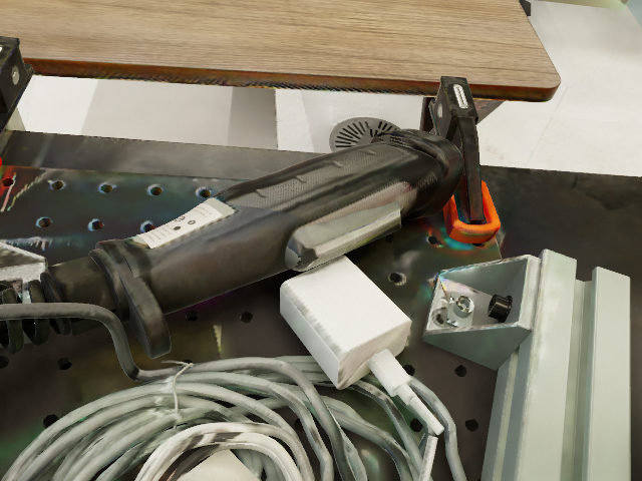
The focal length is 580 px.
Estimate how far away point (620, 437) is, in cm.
21.3
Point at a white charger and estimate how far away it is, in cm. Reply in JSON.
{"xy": [339, 303], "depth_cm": 24.6}
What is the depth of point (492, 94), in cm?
44.6
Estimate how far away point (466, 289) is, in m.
0.286
